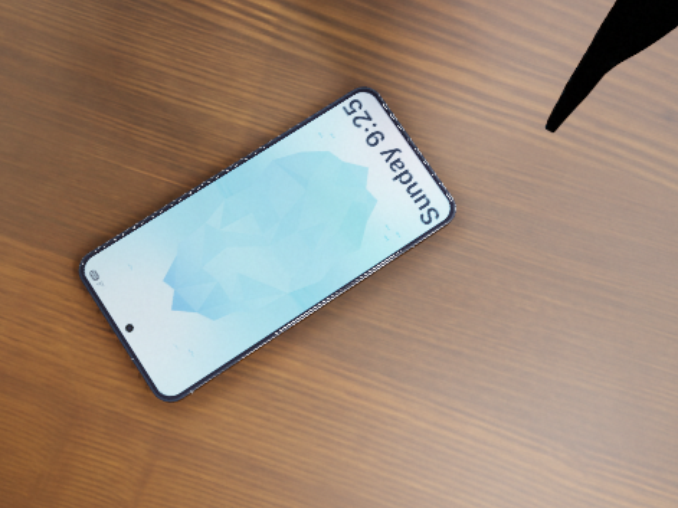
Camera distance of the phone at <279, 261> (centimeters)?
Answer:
roughly 37.2 cm
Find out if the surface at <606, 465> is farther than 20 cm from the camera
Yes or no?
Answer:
yes
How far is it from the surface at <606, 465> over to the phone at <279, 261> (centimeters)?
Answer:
roughly 15.6 cm
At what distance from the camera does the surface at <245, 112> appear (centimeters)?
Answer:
roughly 39.5 cm
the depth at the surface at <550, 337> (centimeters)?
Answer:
roughly 38.0 cm
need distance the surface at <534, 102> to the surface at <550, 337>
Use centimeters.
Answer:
roughly 10.4 cm
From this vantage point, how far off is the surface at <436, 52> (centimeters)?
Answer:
roughly 40.8 cm
